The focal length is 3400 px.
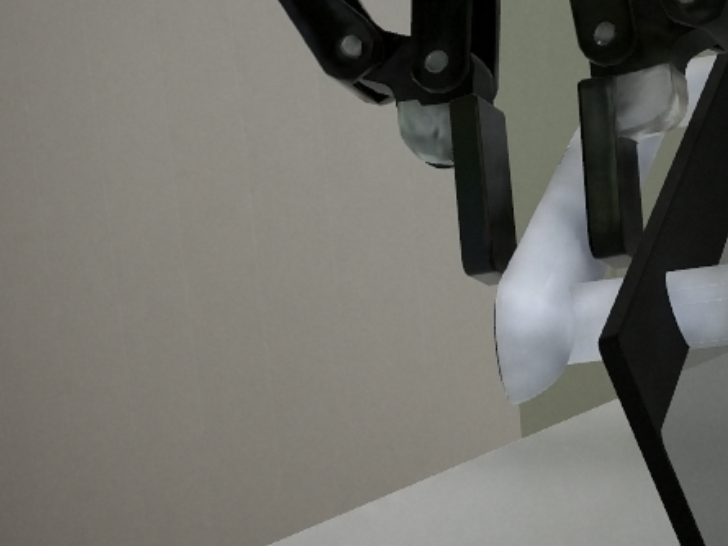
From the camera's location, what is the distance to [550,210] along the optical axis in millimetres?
701

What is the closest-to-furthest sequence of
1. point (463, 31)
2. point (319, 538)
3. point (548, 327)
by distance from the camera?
point (548, 327) → point (463, 31) → point (319, 538)

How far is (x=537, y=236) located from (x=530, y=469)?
0.378 metres

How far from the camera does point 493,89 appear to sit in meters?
0.719

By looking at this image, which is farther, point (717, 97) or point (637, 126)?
point (717, 97)

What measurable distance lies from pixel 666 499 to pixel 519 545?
38.9 centimetres

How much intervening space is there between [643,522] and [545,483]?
0.045 m

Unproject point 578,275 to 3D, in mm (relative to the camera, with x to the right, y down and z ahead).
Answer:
(43, 0, 681)

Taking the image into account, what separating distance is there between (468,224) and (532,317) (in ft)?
0.152

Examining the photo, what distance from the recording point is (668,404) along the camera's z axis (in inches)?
25.17

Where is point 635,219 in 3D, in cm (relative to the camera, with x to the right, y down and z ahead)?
(5.6, -1.1, 70.0)

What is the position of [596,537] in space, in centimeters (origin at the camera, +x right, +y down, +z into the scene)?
(6.9, 7.8, 100.5)

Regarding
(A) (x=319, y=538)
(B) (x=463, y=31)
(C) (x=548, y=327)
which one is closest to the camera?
(C) (x=548, y=327)

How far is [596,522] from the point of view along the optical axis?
1.016m

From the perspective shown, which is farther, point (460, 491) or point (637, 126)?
point (460, 491)

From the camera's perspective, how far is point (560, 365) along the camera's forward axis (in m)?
0.660

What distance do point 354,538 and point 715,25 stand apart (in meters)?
0.363

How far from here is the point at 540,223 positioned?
694 mm

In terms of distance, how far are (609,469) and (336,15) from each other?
1.212ft

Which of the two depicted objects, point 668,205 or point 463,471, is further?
point 463,471

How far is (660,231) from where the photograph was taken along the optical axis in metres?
0.662

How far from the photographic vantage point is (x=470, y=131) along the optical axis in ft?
2.298

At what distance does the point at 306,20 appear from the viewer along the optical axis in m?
0.713
